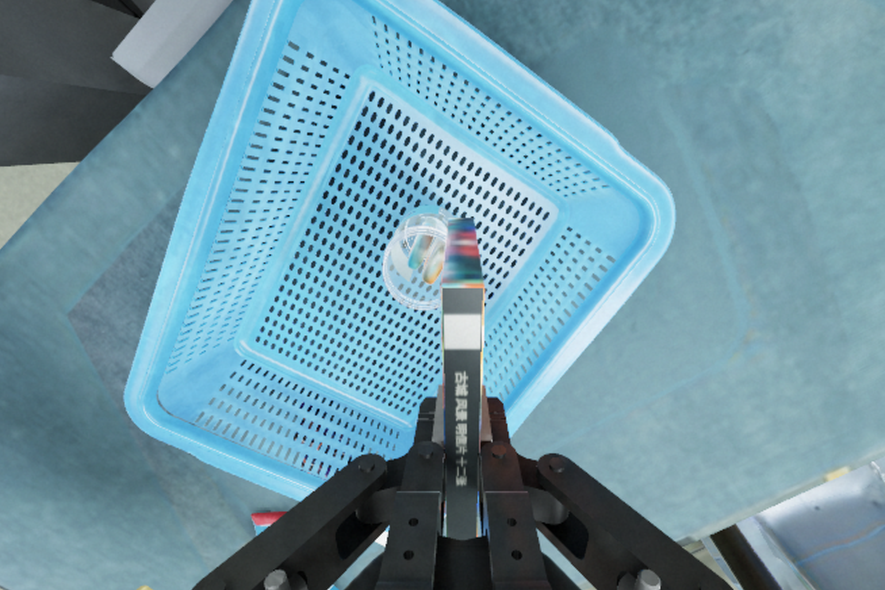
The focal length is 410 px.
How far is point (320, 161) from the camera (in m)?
0.321
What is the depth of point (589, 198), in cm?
29.4
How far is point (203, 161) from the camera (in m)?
0.233
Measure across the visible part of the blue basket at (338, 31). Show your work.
Physical size ≈ 34.8 cm
Edges: (236, 475), (502, 48)
Size in pixels = √((502 − 236)² + (475 − 48)²) = 503 px
